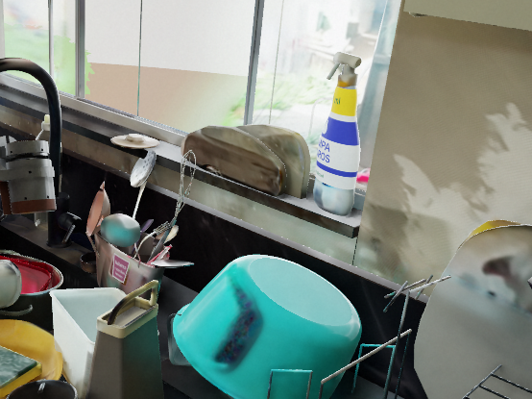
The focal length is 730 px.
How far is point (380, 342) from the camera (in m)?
1.16
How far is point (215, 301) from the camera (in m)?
1.06
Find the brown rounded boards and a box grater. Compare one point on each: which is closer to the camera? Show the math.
Brown rounded boards: pixel (227, 151), depth ≈ 130.5 cm
Box grater: pixel (118, 389), depth ≈ 94.7 cm
Comparison: 94.7 < 130.5
Closer to the camera: box grater
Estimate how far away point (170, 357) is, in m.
1.18
